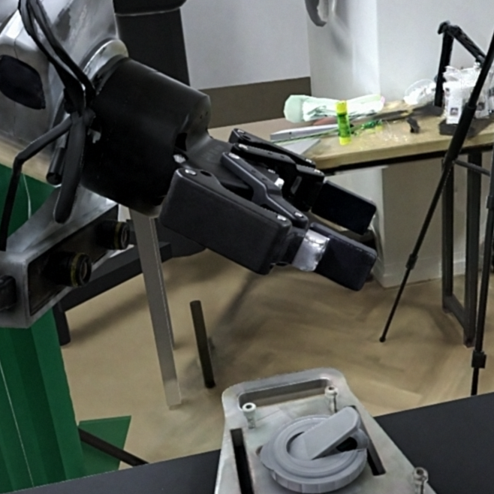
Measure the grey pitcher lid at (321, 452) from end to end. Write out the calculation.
Real size ≈ 9.2 cm
Edges: (264, 466), (368, 442)
Size in the image = √((368 - 264)² + (466 - 442)²) = 107 px
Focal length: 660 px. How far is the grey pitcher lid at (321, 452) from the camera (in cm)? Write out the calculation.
Distance from the camera = focal length × real size / size in the image = 660 × 9.2 / 107 = 56.7 cm
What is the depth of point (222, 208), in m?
0.301
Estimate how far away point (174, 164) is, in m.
0.333
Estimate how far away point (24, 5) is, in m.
0.279
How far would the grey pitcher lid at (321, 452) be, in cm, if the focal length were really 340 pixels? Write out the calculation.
Distance from the camera = focal length × real size / size in the image = 340 × 9.2 / 107 = 29.2 cm
